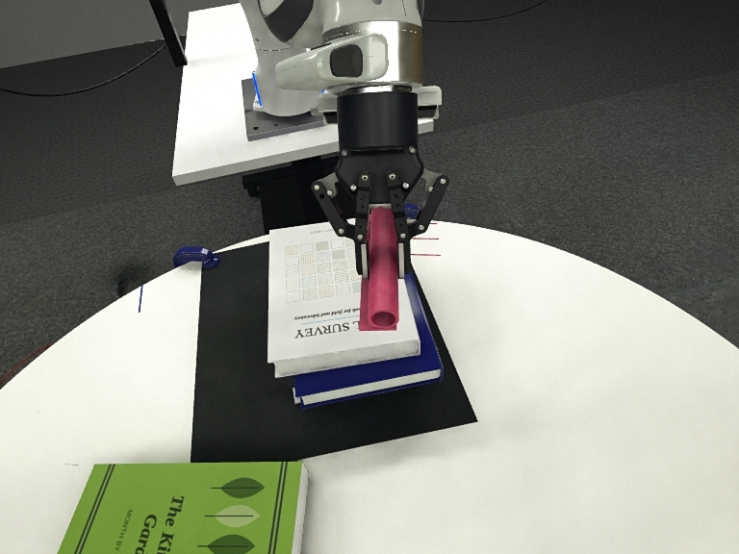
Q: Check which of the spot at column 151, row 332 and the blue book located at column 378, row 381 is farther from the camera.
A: The spot at column 151, row 332.
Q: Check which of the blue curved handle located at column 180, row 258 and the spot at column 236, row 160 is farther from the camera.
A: The spot at column 236, row 160.
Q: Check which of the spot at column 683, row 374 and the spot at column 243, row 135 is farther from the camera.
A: The spot at column 243, row 135.
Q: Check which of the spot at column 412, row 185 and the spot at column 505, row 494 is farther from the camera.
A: The spot at column 505, row 494.
